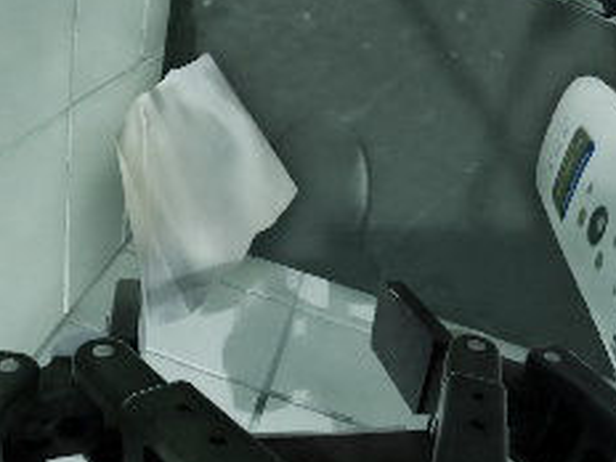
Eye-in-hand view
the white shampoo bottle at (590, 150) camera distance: 240 mm
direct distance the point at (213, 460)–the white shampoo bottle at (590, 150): 225 mm
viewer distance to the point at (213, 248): 268 mm
